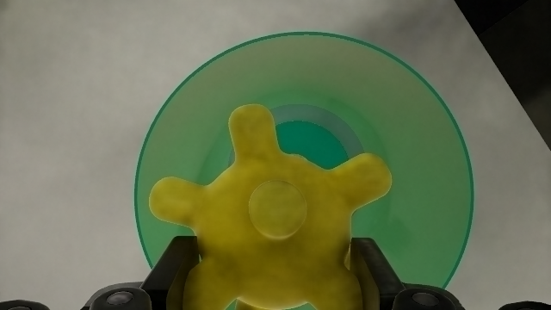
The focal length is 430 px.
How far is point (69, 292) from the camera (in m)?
0.292
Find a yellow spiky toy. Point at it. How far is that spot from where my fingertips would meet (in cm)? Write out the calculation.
Where the fingertips would meet: pixel (273, 262), depth ≈ 13.5 cm
Yellow spiky toy: pixel (281, 201), depth ≈ 10.0 cm
Forward = object depth − fingertip depth = 10.0 − 13.5 = -3.5 cm
Right of the fingertips ≈ 0.2 cm
Down from the fingertips ≈ -2.3 cm
Distance = √(forward² + right² + down²) = √((-3.5)² + 0.2² + (-2.3)²) = 4.2 cm
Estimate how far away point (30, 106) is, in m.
0.276
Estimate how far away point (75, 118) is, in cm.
27.7
